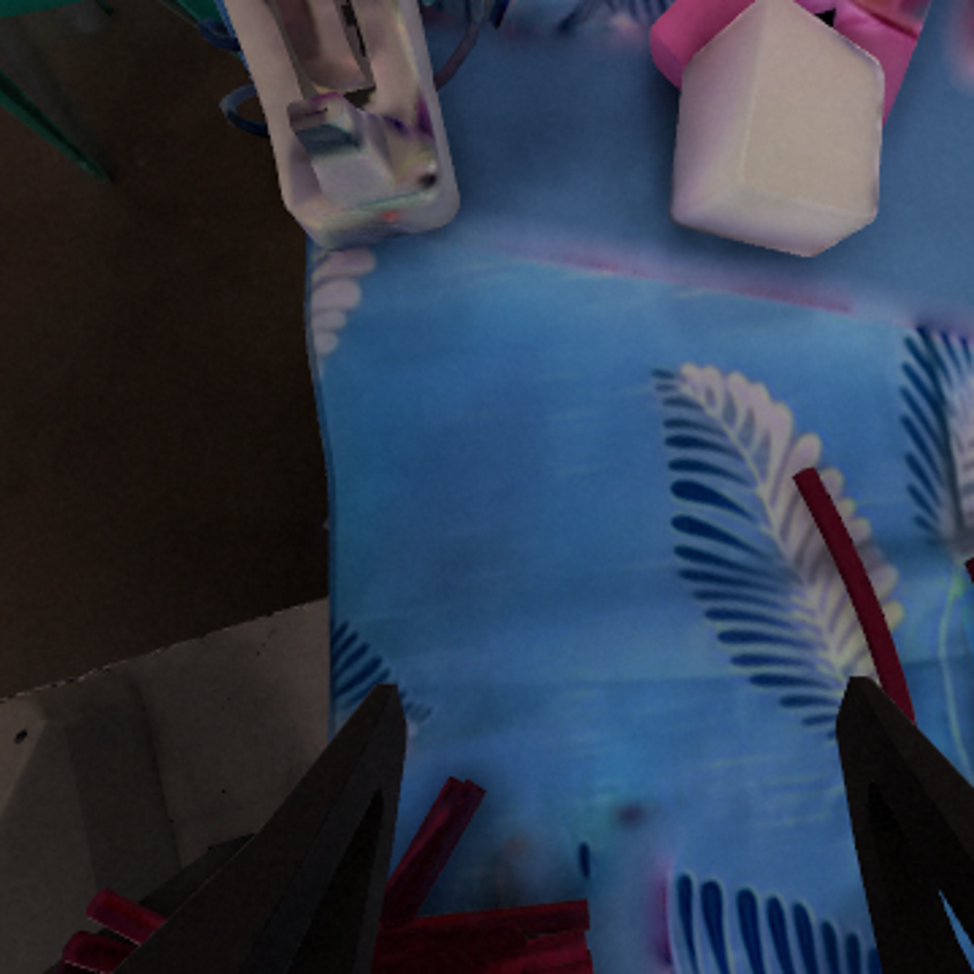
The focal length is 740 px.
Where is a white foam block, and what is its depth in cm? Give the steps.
Location: (769, 171)
Edges: (768, 248), (794, 3)
Span in the image = √((794 − 768)² + (248 − 3)²) = 246 px
Actual span ≈ 6.7 cm
Distance from the camera = focal length × actual span / span in the image = 740 × 6.7 / 246 = 20.2 cm
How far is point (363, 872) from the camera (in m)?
0.107
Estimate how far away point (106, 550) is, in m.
0.982
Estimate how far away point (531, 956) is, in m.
0.203
